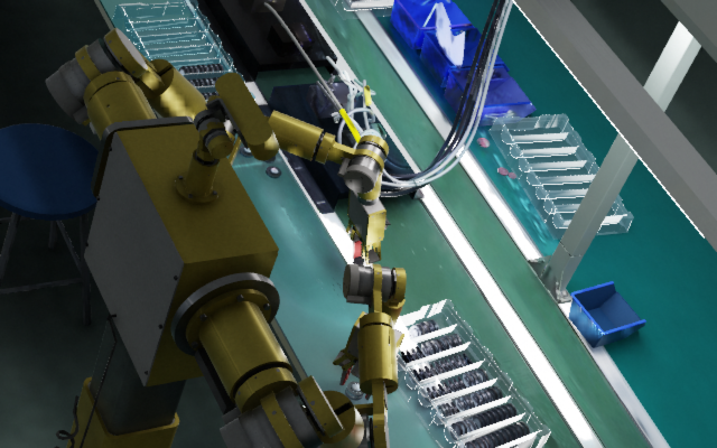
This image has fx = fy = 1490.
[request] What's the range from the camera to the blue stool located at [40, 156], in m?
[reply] 3.59
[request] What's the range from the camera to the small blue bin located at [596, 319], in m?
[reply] 3.30
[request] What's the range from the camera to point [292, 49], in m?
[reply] 3.57
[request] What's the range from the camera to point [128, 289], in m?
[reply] 2.40
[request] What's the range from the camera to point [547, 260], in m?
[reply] 3.31
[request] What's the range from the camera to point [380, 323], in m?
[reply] 2.57
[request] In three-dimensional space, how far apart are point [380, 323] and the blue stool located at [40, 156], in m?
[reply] 1.35
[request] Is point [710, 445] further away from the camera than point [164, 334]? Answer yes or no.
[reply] yes
